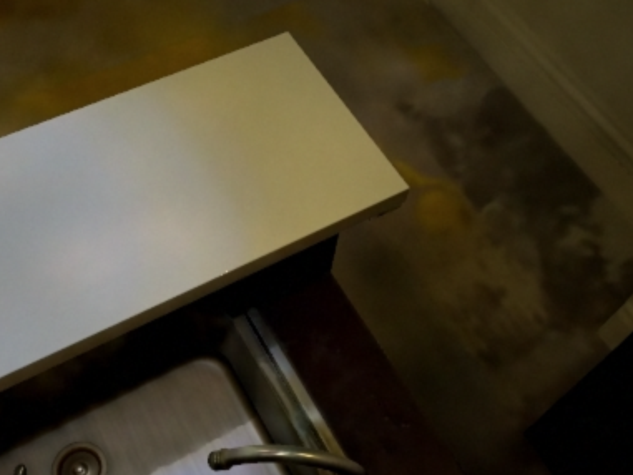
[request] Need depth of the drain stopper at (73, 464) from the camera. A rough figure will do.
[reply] 4 ft.
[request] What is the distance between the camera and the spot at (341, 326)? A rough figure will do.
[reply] 3 ft.
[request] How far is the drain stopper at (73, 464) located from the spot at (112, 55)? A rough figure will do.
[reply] 5 ft.
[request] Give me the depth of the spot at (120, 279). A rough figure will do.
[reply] 3 ft.
